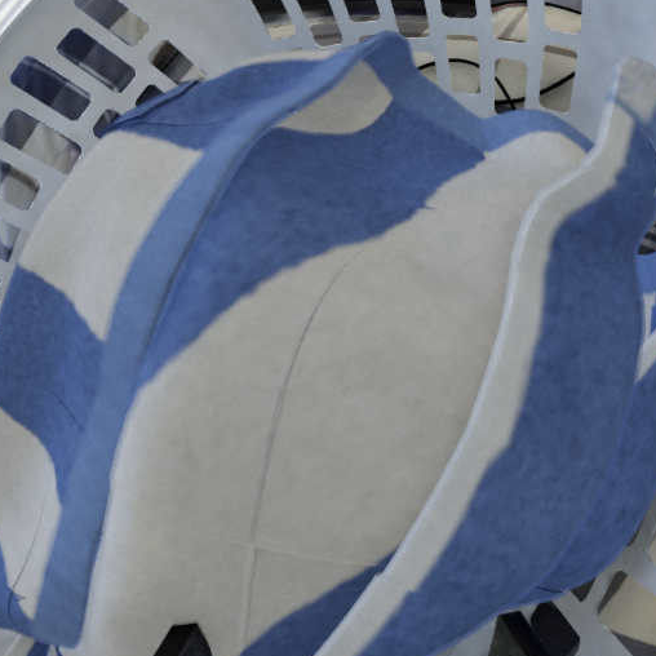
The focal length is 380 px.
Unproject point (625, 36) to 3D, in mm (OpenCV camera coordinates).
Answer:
(156, -163, 118)

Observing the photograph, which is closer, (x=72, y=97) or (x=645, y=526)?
(x=645, y=526)

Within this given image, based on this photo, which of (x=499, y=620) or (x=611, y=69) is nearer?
(x=499, y=620)

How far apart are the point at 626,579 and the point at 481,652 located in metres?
0.099

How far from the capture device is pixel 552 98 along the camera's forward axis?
0.230m

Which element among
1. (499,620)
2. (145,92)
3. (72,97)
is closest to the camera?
(499,620)

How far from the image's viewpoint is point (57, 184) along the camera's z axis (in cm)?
19.7

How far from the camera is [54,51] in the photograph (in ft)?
0.512

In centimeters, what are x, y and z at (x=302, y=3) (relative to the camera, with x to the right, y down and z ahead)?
(-3.8, -42.7, 37.4)

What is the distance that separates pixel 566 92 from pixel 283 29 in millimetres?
353

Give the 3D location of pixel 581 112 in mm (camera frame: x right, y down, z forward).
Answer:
(166, -147, 187)

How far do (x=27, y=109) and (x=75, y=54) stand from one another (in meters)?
0.342

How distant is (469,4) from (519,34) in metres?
0.084

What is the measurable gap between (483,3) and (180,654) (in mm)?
320

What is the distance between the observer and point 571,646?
13.3 centimetres

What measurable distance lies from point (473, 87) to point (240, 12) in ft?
0.635

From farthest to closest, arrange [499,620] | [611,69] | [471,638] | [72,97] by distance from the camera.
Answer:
[72,97] → [471,638] → [611,69] → [499,620]

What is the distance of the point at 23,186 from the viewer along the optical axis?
0.376 meters

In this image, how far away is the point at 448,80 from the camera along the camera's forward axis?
0.227m

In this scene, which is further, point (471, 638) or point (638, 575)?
point (471, 638)

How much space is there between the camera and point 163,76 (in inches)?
8.69

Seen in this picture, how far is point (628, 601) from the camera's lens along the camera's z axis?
12.6cm

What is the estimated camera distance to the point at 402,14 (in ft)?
1.106
